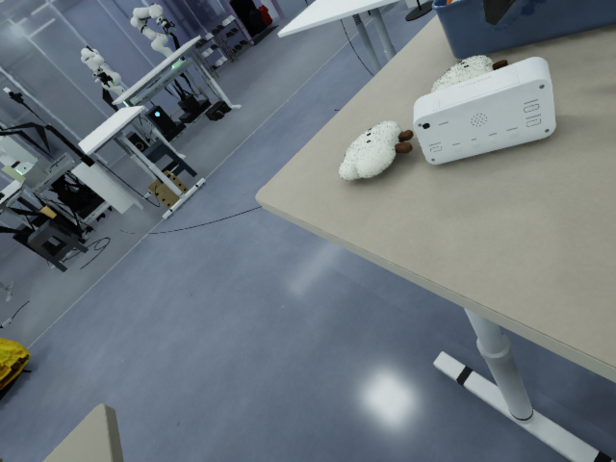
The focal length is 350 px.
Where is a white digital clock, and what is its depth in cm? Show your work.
Location: (439, 122)
Endpoints: (476, 77), (494, 150)
Apparent size = √((494 − 476)² + (150 − 77)²) = 75 px
Real size ≈ 8.2 cm
Depth = focal length × real size / apparent size = 350 × 8.2 / 75 = 38.3 cm
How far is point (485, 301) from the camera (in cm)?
28.9
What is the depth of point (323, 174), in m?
0.562
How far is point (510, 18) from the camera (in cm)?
48.4
